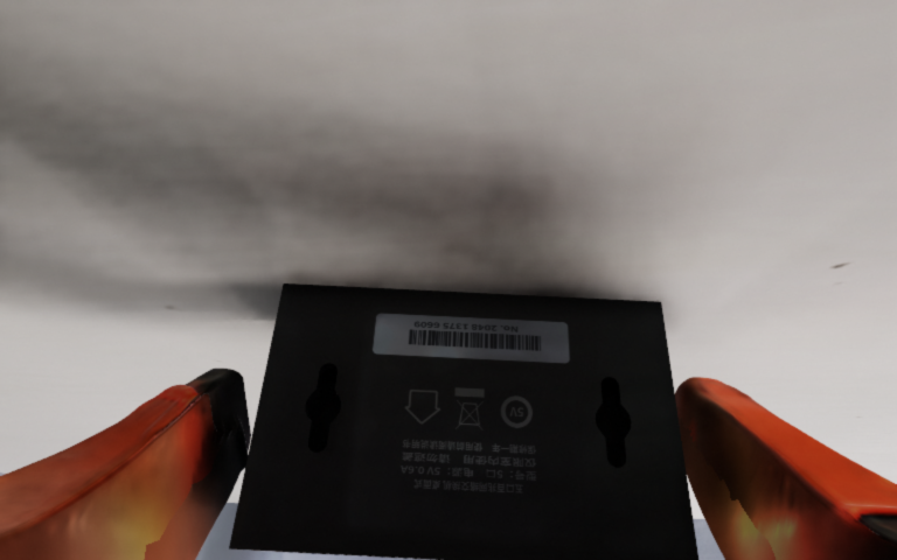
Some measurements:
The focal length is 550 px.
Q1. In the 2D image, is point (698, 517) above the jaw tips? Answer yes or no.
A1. no

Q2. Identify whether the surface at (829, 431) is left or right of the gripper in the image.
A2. right

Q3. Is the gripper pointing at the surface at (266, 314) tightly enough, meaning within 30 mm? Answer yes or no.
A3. no

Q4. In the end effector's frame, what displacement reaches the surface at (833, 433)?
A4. right by 146 mm, down by 66 mm, forward by 81 mm

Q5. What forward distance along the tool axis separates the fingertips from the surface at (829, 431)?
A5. 79 mm

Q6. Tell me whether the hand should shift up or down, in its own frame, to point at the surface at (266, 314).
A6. up

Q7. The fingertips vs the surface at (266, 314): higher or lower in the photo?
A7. lower

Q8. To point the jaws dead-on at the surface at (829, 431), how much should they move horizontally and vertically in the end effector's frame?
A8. right by 143 mm, down by 63 mm

